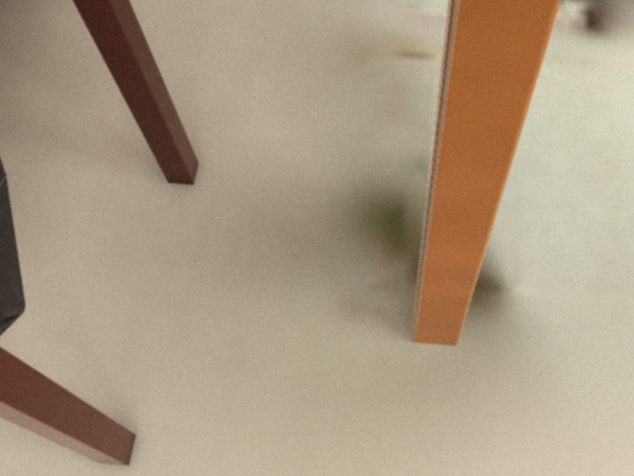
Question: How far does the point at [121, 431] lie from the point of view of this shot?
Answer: About 27 inches from the camera.

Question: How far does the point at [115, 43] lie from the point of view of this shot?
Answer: About 25 inches from the camera.

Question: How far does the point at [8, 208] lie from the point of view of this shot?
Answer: About 4 inches from the camera.

